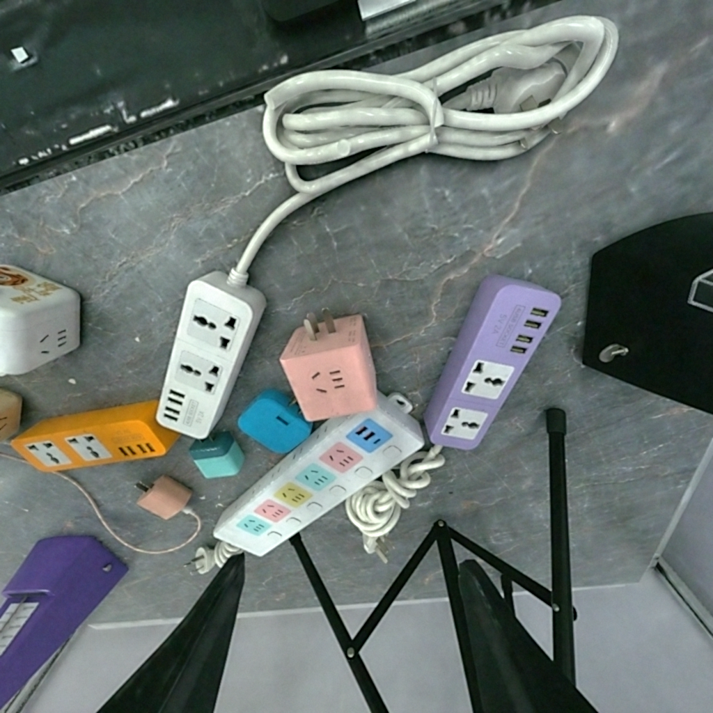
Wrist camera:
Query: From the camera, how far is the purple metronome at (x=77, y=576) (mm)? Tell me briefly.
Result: About 394 mm from the camera.
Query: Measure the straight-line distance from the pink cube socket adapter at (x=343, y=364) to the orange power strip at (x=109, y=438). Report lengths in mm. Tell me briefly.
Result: Estimated: 262 mm.
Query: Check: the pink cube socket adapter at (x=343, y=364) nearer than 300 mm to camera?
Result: Yes.
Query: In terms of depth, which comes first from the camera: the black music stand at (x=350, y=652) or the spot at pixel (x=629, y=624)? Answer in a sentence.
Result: I'd say the black music stand at (x=350, y=652).
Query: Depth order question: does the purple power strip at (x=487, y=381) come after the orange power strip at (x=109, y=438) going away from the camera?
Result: No.
